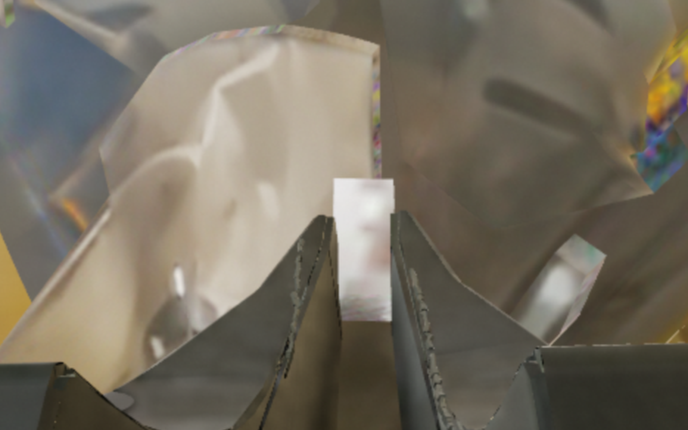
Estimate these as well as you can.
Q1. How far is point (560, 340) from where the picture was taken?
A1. 22.4 centimetres

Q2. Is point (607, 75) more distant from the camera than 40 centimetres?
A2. No

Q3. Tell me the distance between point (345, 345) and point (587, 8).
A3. 9.5 centimetres

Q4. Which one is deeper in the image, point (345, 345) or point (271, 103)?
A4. Point (345, 345)

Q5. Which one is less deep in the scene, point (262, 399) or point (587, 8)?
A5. Point (262, 399)

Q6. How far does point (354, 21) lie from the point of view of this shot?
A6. 19.9 centimetres

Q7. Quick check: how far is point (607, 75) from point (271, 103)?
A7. 5.7 centimetres

